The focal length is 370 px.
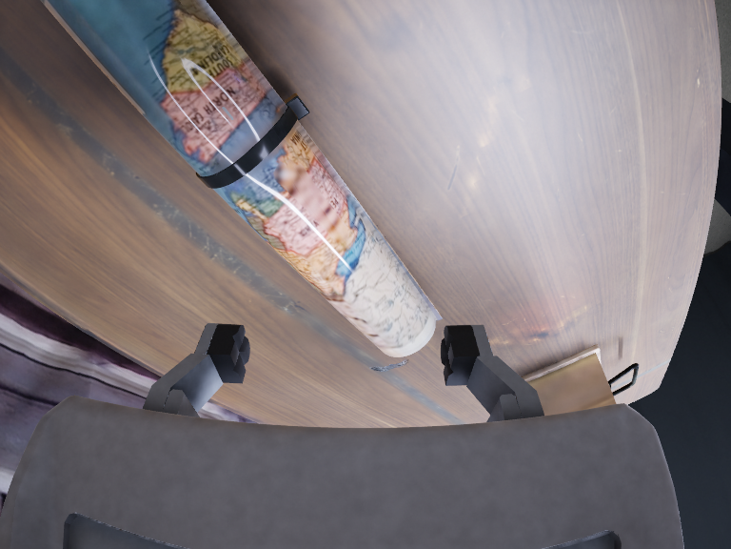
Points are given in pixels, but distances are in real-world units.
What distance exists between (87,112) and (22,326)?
12.23 inches

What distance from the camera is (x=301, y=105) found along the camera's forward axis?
0.621 feet

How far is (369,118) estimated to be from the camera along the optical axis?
0.736 feet

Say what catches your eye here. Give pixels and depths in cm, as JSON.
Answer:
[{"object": "rolled map", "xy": [231, 136], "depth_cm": 17.4}]

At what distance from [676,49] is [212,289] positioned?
0.459m

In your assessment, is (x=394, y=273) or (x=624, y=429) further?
(x=394, y=273)

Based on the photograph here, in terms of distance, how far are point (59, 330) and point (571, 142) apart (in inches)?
23.38

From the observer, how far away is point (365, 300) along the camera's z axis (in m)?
0.264

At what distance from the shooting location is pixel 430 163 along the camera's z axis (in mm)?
251

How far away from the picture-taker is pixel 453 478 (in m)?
0.078

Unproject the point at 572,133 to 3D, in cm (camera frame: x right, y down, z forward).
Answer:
(15.7, -10.6, 23.2)

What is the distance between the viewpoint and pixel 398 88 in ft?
0.687

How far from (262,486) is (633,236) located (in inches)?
15.70

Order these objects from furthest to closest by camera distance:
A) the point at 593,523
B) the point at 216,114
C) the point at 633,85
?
the point at 633,85 → the point at 216,114 → the point at 593,523

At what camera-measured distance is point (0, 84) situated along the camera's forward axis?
153 millimetres

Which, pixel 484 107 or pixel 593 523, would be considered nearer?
pixel 593 523

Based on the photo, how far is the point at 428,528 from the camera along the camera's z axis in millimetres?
68

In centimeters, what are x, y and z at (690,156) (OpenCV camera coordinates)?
(31.0, -11.2, 23.9)
